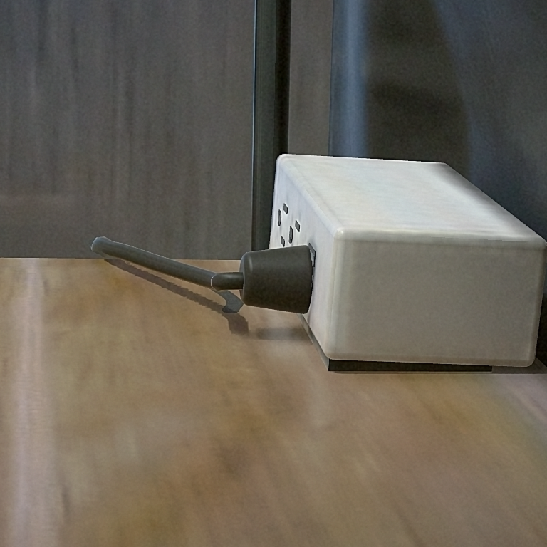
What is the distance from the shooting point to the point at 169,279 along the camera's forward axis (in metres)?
0.644

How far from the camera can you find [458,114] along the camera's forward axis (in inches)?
27.02

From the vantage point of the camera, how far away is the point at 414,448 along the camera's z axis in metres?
0.469

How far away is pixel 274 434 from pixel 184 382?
2.11 inches

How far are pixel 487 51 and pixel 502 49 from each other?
0.90 inches

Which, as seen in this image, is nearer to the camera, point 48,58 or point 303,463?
point 303,463

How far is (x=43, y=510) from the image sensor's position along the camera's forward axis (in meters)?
0.412

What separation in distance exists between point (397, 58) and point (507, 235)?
0.599 ft

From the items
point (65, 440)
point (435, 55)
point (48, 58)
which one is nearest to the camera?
point (65, 440)

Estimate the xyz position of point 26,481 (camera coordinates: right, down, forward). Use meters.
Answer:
(-0.064, 0.054, 0.431)

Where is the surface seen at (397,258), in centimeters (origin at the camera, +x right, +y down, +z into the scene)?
(4.0, -0.5, 52.7)

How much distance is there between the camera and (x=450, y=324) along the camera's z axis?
53.5cm

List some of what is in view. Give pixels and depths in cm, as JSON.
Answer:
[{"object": "white power outlet box", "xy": [409, 232], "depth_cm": 52.8}]

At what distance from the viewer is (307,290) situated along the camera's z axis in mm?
561

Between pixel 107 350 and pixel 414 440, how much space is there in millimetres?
122

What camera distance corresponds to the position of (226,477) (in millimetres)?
440

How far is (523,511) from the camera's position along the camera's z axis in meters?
0.426

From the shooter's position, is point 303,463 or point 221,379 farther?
point 221,379
